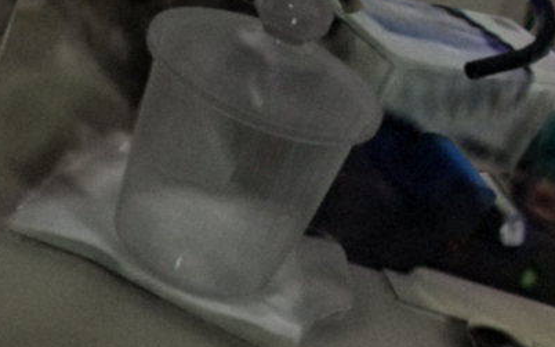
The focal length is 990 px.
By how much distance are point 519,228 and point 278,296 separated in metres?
0.133

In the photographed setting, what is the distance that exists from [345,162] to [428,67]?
0.187 feet

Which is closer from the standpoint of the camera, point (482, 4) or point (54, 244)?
point (54, 244)

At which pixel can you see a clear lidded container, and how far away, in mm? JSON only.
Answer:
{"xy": [291, 89], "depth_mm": 324}

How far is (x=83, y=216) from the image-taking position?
1.199ft

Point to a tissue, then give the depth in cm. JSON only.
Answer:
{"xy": [315, 275], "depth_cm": 39.4}

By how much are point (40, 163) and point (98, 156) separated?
30mm

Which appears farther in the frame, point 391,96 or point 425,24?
point 425,24

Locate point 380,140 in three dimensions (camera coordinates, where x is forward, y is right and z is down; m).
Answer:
(0.453, 0.047, -0.015)

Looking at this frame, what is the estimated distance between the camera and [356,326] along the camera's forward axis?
39.2 centimetres

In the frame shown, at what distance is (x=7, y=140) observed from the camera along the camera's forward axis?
1.261ft

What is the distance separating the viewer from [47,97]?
40.2 cm

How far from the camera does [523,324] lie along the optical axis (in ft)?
1.476

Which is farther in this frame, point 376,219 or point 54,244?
point 376,219

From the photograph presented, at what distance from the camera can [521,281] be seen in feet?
1.571

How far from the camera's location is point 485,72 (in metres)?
0.416

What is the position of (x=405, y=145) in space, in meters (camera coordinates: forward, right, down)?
(0.467, 0.060, -0.013)

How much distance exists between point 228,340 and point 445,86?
0.176 metres

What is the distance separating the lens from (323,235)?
0.421 m
